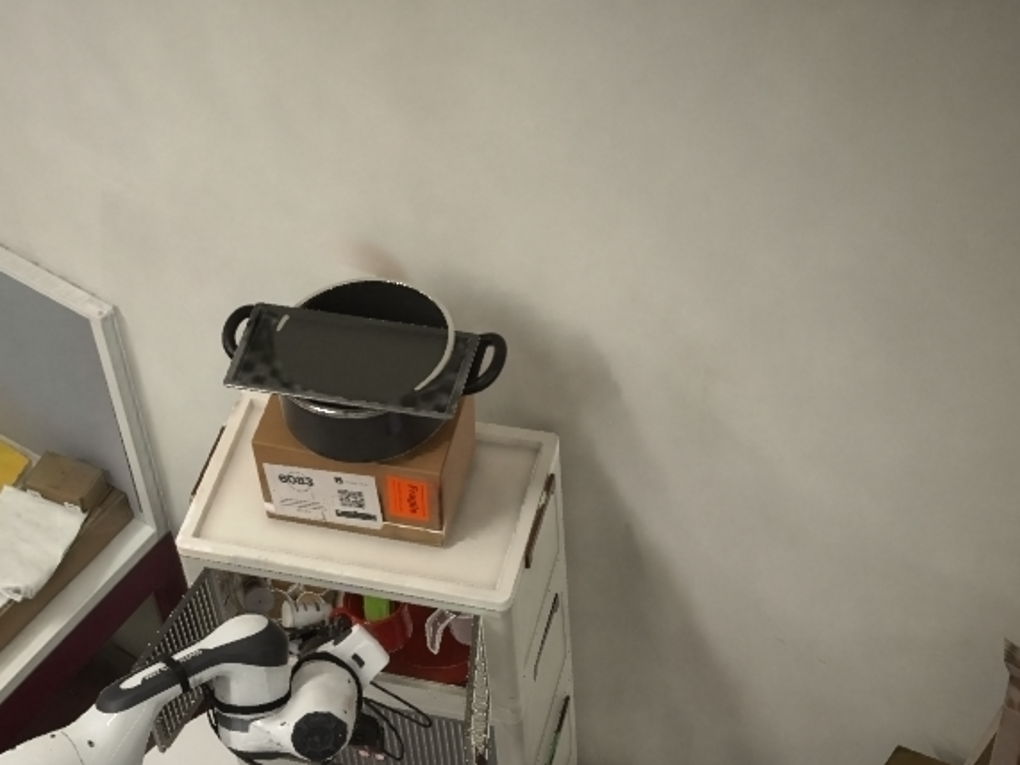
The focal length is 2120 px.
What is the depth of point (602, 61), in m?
2.409
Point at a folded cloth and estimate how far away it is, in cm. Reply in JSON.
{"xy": [33, 529], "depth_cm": 385.9}
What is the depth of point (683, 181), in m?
2.460
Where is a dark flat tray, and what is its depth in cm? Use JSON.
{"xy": [322, 354], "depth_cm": 270.1}
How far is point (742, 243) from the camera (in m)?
2.468
